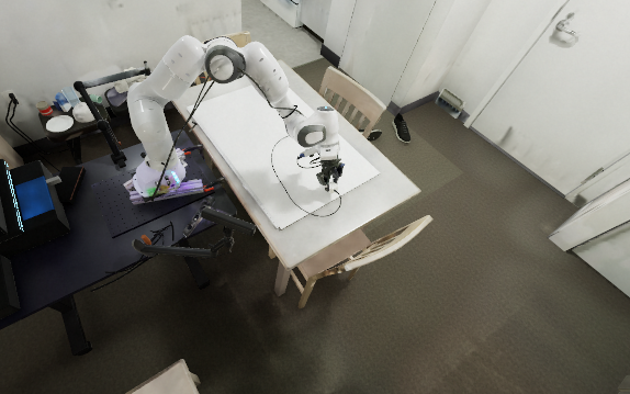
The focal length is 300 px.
Question: Range to the spot at pixel (97,6)? Spell it out.
Answer: One hundred seventy-eight centimetres

Question: The chair at (342,250) vs the black box at (32,201): is the first one nearer the camera? Return a boolean.
Answer: False

Question: I want to know how far the spot at pixel (131,349) is from the camera. Spell it out.
Answer: One hundred forty-seven centimetres

Question: What distance is there between the chair at (342,250) and the black box at (32,201)? Spell it out.
Answer: One hundred thirty-eight centimetres

Question: Which is closest to the camera between the spot at pixel (280,246) and the spot at pixel (555,281)?
Answer: The spot at pixel (280,246)

Question: how far is it the spot at pixel (280,246) to the spot at pixel (131,349)
Spell it out.
Answer: One hundred twelve centimetres

